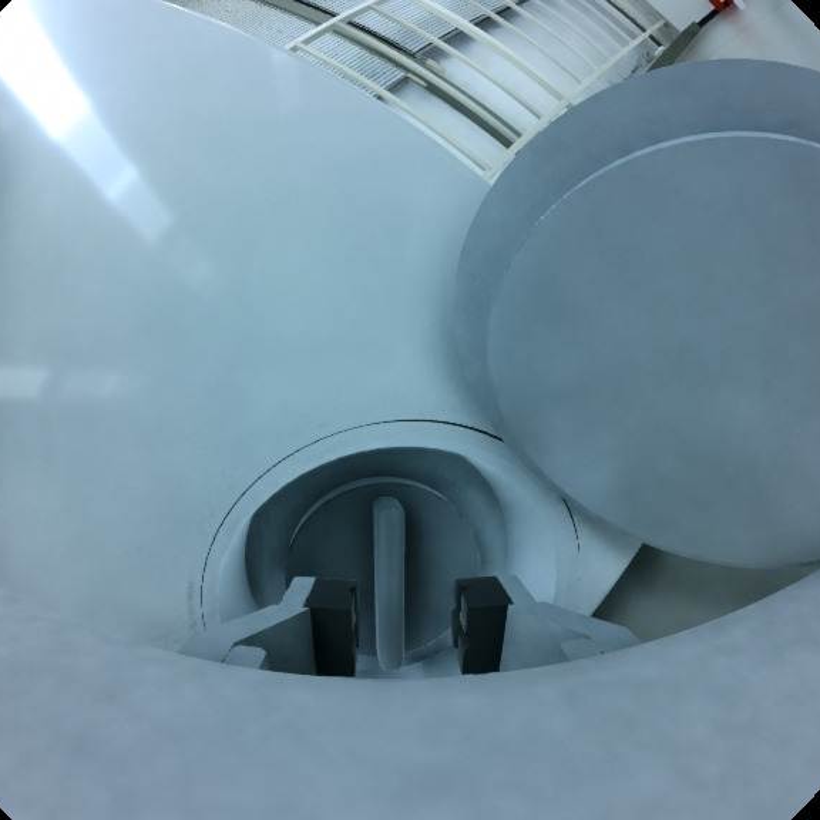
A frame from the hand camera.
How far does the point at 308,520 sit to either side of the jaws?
Should be 2.9 cm to the left.

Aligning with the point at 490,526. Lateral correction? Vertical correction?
Roughly 3.3 cm to the right and 0.4 cm up.

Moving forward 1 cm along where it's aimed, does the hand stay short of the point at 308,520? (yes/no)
yes

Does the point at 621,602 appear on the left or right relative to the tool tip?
I'm going with right.

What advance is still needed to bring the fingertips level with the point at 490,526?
About 4.7 cm, forward only.

